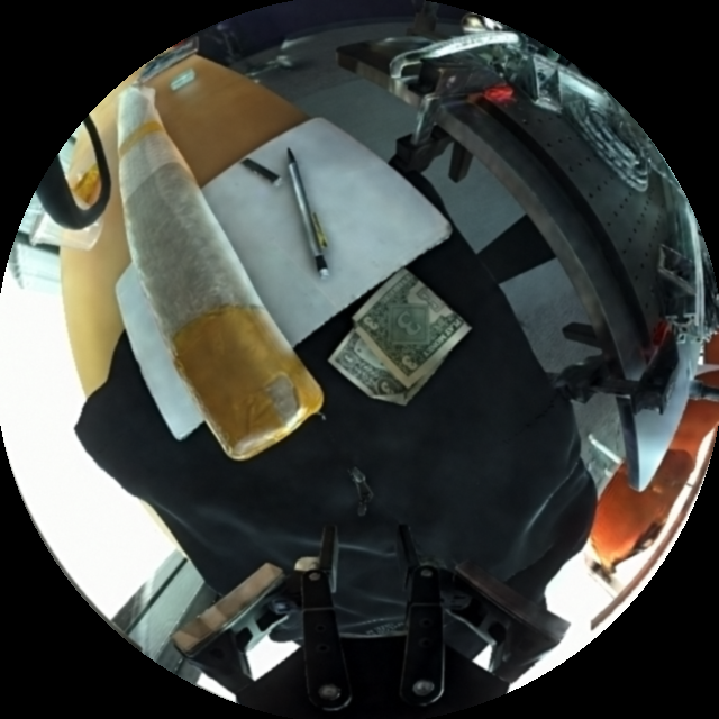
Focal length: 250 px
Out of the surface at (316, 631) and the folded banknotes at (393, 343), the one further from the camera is the folded banknotes at (393, 343).
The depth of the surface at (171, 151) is 12.8 cm.
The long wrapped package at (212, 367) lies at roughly 12.0 cm from the camera.
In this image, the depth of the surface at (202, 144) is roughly 19.3 cm.
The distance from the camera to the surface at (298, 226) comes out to 17.7 cm.
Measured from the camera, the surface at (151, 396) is 18.8 cm away.
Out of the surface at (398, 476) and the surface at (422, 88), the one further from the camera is the surface at (398, 476).
